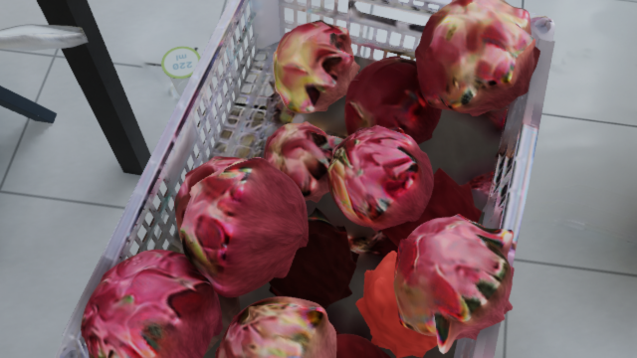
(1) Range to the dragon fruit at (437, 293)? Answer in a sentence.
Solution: Seen from the camera, the dragon fruit at (437, 293) lies at a depth of 52.3 centimeters.
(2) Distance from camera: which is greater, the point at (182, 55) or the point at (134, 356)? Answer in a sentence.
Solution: When the point at (182, 55) and the point at (134, 356) are compared by camera distance, the farther is the point at (182, 55).
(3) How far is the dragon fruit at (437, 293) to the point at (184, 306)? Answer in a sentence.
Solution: The real-world distance between the dragon fruit at (437, 293) and the point at (184, 306) is approximately 19.0 centimeters.
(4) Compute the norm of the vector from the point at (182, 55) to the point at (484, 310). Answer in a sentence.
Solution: The 3D distance between the point at (182, 55) and the point at (484, 310) comes to 95.8 centimeters.
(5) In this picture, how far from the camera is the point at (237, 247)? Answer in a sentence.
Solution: The camera sees the point at (237, 247) at a depth of 53.8 centimeters.
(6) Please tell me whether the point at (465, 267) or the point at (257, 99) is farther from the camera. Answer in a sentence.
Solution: Ranking the point at (465, 267) and the point at (257, 99) by depth, the farther comes out as the point at (257, 99).
